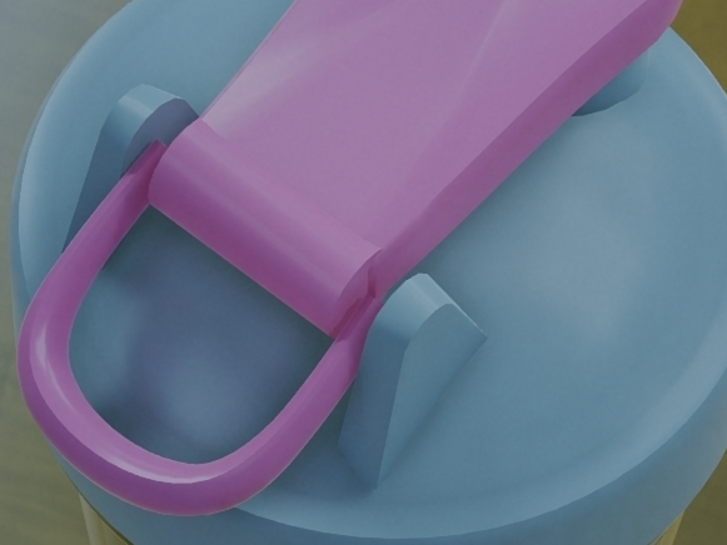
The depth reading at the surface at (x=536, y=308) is 0.39 m.
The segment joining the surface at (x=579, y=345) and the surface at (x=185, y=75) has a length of 0.06 m.
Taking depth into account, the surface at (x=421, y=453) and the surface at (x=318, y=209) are 0.03 m apart.
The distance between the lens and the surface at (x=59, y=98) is 0.42 m.
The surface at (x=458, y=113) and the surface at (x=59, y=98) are 0.06 m apart.
